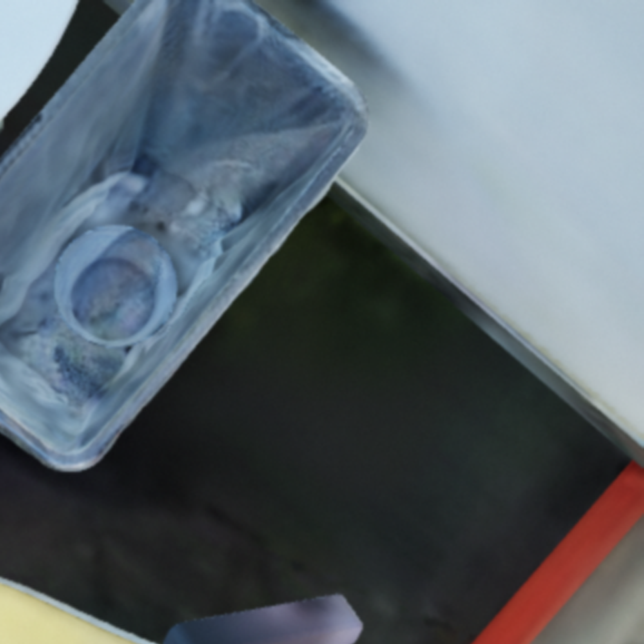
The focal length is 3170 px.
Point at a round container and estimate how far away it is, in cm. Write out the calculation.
Pixel: (138, 291)
Edge pixels: (71, 243), (158, 330)
Size in pixels = √((158 − 71)² + (330 − 243)²) = 123 px
Physical size ≈ 14.9 cm
Distance = focal length × physical size ÷ size in pixels = 3170 × 14.9 ÷ 123 = 384.0 cm
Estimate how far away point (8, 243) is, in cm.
370.2
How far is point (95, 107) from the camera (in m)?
3.572
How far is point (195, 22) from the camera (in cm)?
354.0
